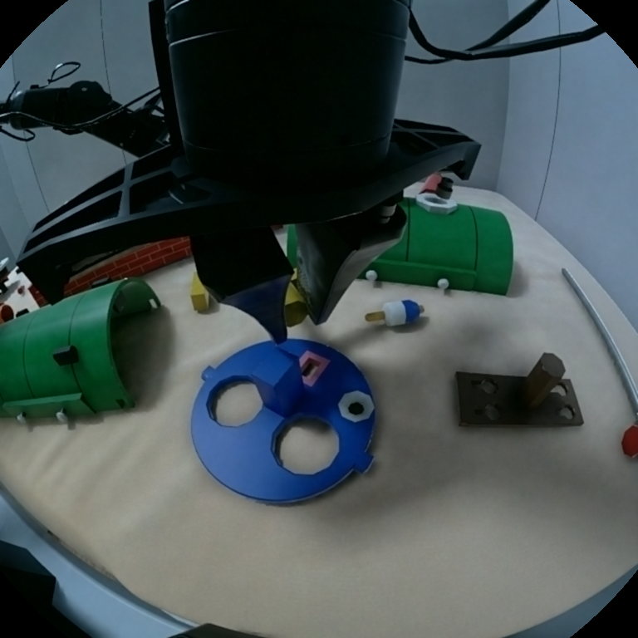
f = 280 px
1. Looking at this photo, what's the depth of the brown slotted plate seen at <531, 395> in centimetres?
approx. 12.0 cm
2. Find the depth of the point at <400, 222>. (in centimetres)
approx. 8.2 cm
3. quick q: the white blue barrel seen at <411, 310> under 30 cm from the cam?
yes
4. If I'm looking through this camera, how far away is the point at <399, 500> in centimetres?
approx. 10.8 cm
